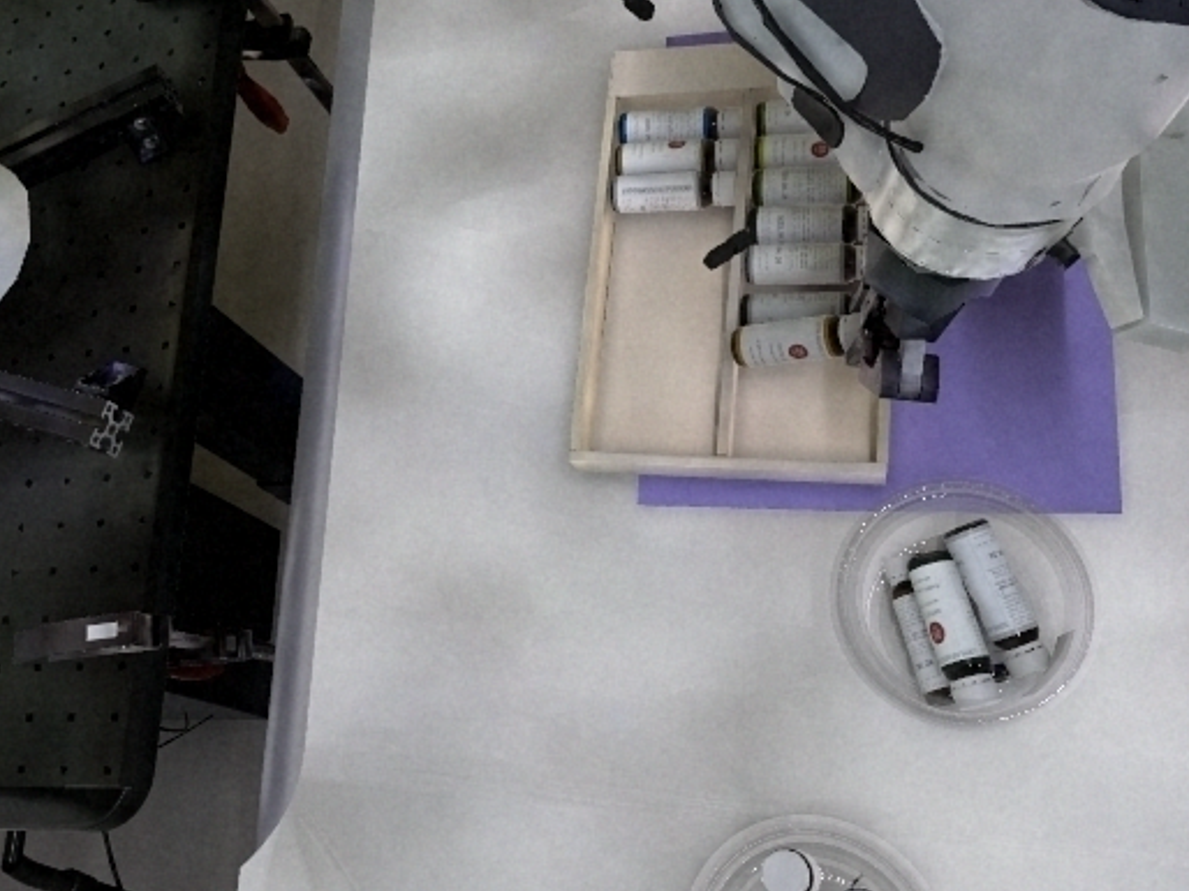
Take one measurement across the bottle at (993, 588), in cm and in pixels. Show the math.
Actual size ≈ 6.4 cm
Edge pixels: (963, 525), (1020, 645)
Size in the image = √((1020 - 963)² + (645 - 525)²) = 133 px
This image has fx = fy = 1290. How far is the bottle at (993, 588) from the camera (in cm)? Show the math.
Distance = focal length × actual size / size in the image = 1290 × 6.4 / 133 = 62.1 cm
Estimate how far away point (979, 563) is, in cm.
65.3
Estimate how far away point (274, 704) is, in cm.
80.9
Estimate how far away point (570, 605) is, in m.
0.761
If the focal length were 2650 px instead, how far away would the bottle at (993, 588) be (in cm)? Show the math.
Distance = focal length × actual size / size in the image = 2650 × 6.4 / 133 = 127.5 cm
